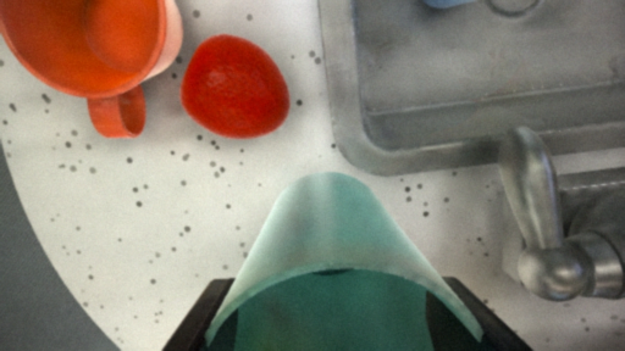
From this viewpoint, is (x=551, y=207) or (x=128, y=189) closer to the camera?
(x=551, y=207)

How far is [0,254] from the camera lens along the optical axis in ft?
0.969

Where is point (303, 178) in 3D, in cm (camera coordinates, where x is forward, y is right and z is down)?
(11.2, -0.3, 0.1)

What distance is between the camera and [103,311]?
0.663ft

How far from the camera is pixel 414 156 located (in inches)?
7.01

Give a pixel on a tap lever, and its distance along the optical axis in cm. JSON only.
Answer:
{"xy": [543, 260], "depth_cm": 14.6}

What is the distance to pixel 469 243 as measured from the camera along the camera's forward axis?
0.195 m

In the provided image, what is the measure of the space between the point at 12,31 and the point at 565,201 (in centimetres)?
23.8

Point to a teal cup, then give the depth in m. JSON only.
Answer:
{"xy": [311, 240], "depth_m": 0.060}

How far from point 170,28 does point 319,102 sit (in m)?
0.071

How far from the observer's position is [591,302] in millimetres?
206

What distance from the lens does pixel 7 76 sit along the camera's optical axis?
0.168 metres

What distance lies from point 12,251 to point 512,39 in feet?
1.334

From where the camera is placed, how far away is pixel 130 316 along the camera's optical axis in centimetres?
20.3

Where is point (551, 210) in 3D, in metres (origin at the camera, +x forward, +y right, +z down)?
(0.146, 0.097, 0.014)

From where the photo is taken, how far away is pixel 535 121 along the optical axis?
18.8 cm

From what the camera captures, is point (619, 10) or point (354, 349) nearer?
point (354, 349)

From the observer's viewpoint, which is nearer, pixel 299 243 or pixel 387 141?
pixel 299 243

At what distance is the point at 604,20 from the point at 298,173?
0.721ft
